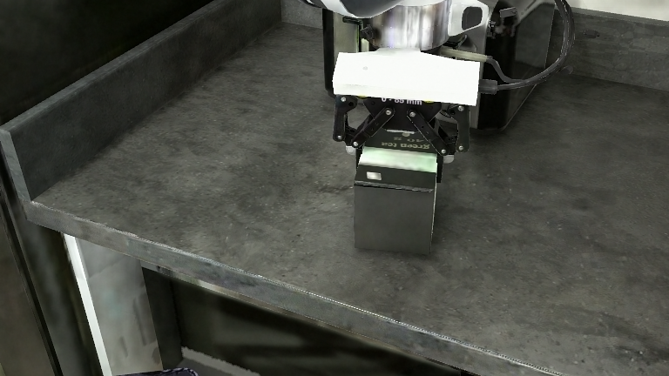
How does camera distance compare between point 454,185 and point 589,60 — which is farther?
point 589,60

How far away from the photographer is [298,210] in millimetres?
907

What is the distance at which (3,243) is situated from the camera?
96.2 cm

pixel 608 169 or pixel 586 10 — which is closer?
pixel 608 169

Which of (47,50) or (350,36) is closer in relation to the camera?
(47,50)

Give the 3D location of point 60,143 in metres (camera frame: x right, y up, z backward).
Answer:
(-0.348, 0.057, -0.954)

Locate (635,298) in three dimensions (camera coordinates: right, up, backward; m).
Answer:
(0.309, -0.113, -0.773)

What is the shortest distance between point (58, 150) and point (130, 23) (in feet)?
0.770

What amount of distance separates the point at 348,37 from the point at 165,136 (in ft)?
0.961

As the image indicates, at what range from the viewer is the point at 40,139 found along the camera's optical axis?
922mm

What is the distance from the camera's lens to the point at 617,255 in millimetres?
828

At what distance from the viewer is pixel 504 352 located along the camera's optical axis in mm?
715

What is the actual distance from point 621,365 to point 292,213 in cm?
40.0

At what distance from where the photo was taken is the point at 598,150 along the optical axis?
1.007 meters

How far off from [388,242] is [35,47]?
0.501 m

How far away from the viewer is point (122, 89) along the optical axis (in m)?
1.035

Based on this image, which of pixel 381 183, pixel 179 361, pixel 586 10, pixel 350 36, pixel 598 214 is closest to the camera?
pixel 381 183

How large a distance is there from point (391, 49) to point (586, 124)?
0.458 m

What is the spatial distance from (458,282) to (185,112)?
20.33 inches

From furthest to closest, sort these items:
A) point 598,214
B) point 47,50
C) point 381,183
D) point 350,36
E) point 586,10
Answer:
1. point 586,10
2. point 350,36
3. point 47,50
4. point 598,214
5. point 381,183

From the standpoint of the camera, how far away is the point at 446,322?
0.749 meters

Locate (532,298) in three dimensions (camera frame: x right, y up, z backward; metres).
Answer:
(0.204, -0.114, -0.774)

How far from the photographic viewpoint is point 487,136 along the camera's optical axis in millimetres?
1041
